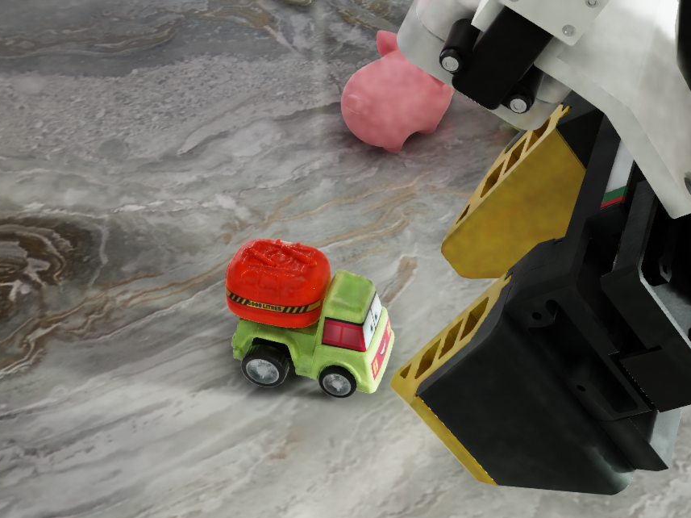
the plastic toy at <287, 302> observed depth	16.6in
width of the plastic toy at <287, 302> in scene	2.0in
